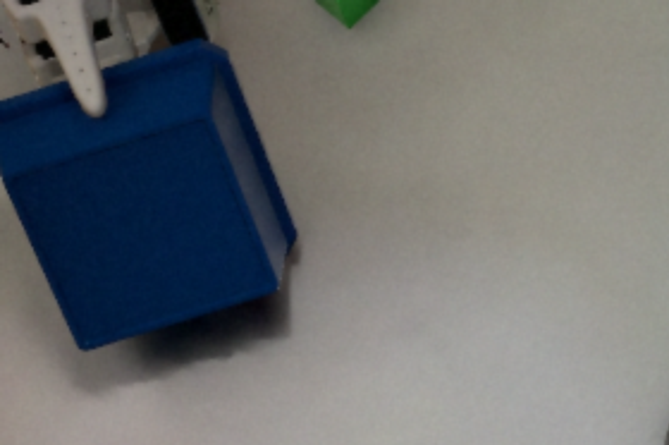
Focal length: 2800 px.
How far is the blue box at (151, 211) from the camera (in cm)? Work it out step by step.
True size ≈ 11.6 cm
Edges: (106, 67), (186, 320)
Apparent size = √((186 − 106)² + (320 − 67)²) = 265 px
Distance = focal length × true size / apparent size = 2800 × 11.6 / 265 = 122.6 cm
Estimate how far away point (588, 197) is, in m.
1.290
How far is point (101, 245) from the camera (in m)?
1.219
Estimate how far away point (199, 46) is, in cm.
122.4
